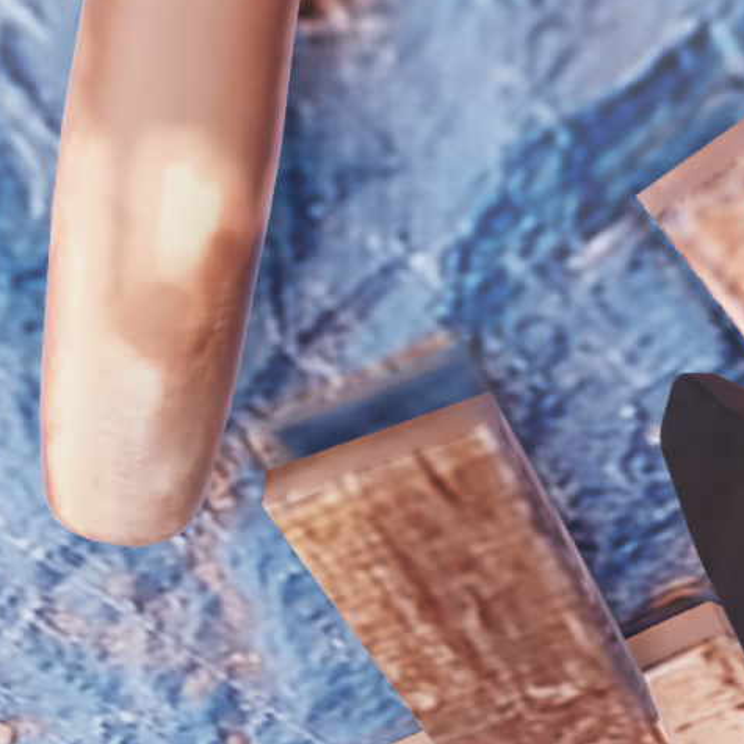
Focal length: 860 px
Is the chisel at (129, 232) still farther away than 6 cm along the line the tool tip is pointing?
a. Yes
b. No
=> b
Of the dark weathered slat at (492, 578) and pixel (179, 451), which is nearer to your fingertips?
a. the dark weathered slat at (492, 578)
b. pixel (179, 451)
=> b
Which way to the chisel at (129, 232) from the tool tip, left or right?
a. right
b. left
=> b
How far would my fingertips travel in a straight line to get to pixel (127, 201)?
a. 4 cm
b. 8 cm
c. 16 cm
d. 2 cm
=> a
